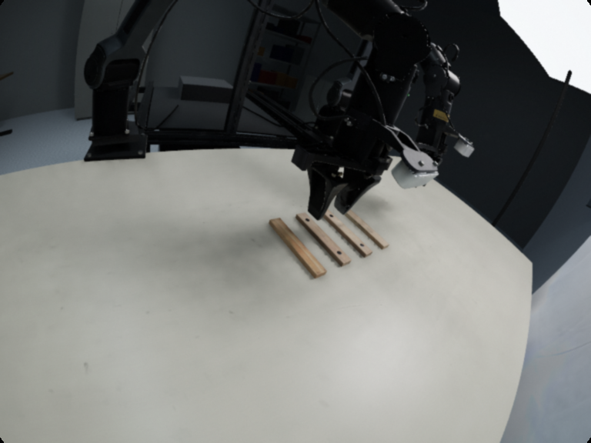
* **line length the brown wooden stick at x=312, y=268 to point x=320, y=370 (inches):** 4.9
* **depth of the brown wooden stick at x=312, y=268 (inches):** 11.9
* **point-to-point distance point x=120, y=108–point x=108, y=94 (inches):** 1.4
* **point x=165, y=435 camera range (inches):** 4.7
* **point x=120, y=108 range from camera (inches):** 13.1
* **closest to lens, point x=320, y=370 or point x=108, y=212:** point x=320, y=370
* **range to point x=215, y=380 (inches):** 6.7
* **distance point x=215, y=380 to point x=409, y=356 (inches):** 8.2
